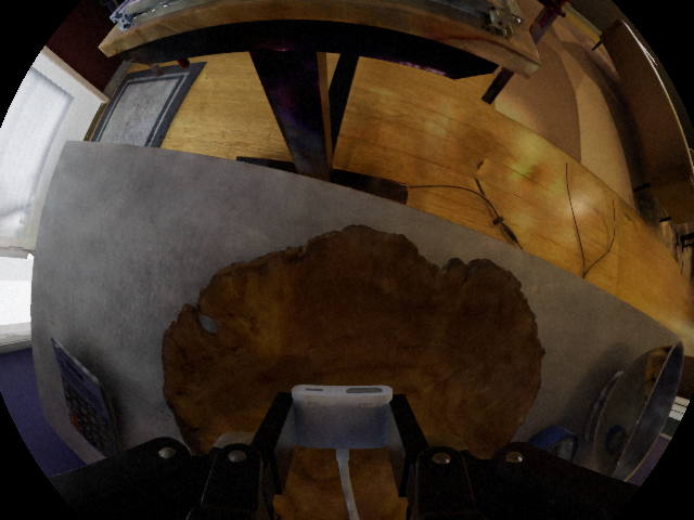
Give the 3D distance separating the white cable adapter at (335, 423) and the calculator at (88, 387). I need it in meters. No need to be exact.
0.25 meters
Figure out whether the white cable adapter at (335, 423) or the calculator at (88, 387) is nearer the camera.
the white cable adapter
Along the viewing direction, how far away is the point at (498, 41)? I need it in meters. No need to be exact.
0.16 meters
